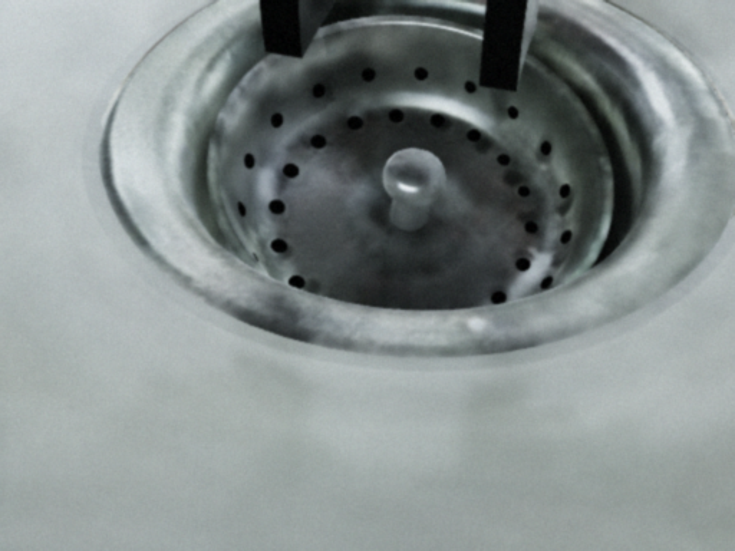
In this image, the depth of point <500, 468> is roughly 124 millimetres.
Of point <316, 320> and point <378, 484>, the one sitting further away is point <316, 320>.
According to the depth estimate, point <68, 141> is 179 millimetres from the camera.
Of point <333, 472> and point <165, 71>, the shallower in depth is point <333, 472>.
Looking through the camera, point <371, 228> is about 210 millimetres away.
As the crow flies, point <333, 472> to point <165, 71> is 103 millimetres.
